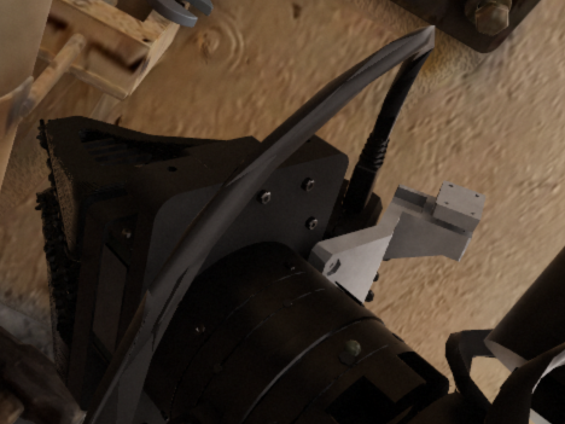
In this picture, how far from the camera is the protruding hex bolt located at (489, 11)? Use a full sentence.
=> The camera sees the protruding hex bolt located at (489, 11) at a depth of 28.8 cm.
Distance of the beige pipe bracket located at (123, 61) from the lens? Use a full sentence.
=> The z-distance from the camera to the beige pipe bracket located at (123, 61) is 28.2 cm.
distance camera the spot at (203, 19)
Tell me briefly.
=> The depth at the spot at (203, 19) is 33.2 cm.
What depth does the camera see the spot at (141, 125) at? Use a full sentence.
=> Seen from the camera, the spot at (141, 125) lies at a depth of 38.5 cm.
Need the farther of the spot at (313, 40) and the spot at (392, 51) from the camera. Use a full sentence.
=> Between the spot at (313, 40) and the spot at (392, 51), the object deeper in the scene is the spot at (313, 40).
